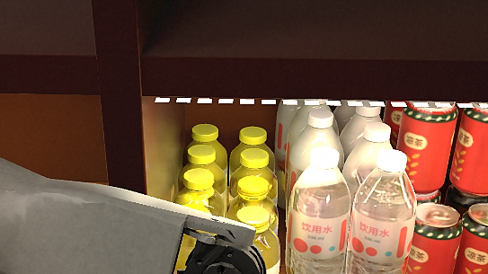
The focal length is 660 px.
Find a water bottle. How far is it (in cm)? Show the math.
Location: (324, 214)
Edge pixels: (285, 239), (346, 245)
Span in the image = √((346 - 285)² + (245 - 239)²) = 61 px
Real span ≈ 7.0 cm
Depth = focal length · real span / span in the image = 660 · 7.0 / 61 = 75.7 cm
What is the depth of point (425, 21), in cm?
68.4
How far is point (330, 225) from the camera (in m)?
0.74
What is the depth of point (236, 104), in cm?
103.8
